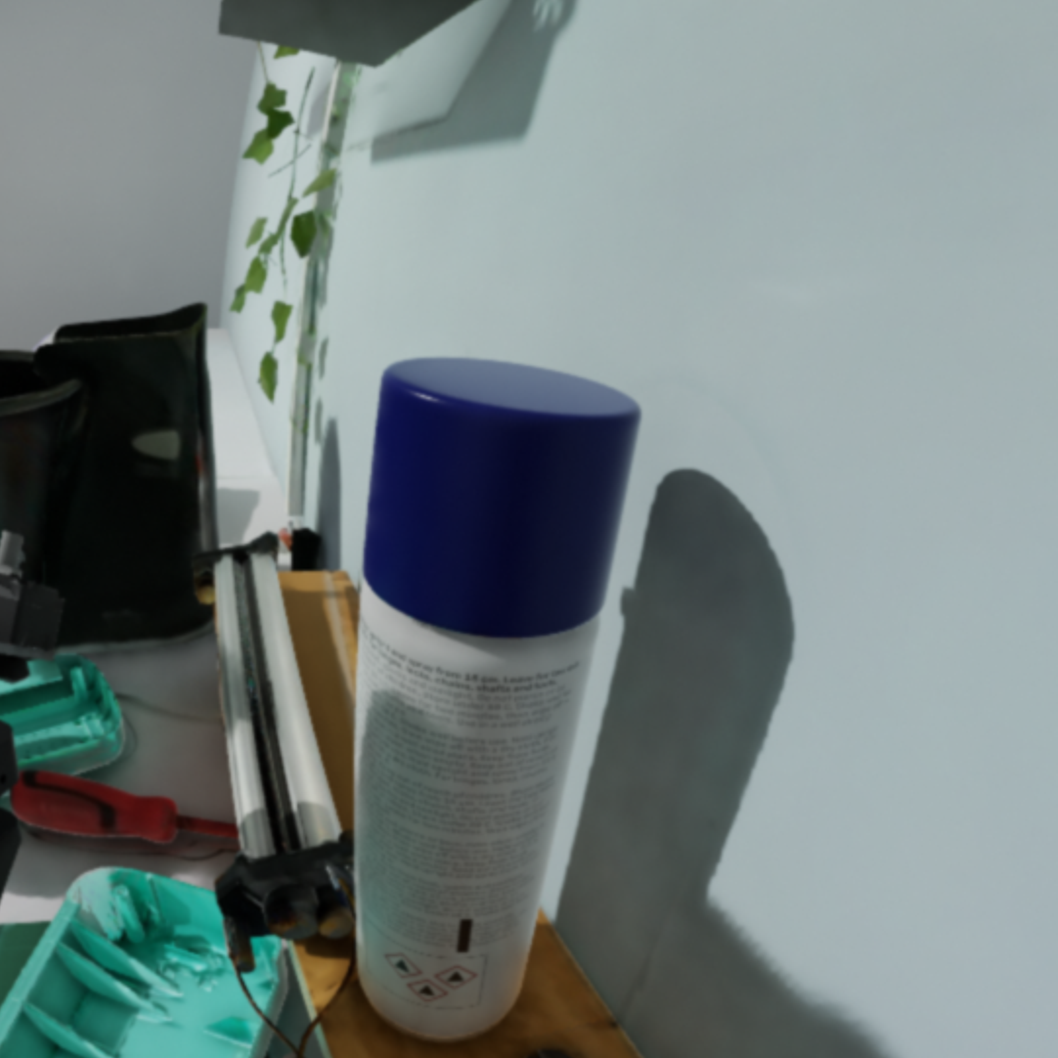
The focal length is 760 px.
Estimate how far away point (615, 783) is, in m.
0.224
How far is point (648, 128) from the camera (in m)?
0.199
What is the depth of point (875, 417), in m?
0.139
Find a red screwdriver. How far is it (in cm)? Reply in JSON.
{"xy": [42, 794], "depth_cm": 29.4}
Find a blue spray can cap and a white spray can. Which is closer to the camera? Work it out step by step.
Blue spray can cap: pixel (517, 440), depth ≈ 13.4 cm
White spray can: pixel (452, 724), depth ≈ 15.5 cm
Compare the depths: 13.4 < 15.5
Answer: blue spray can cap
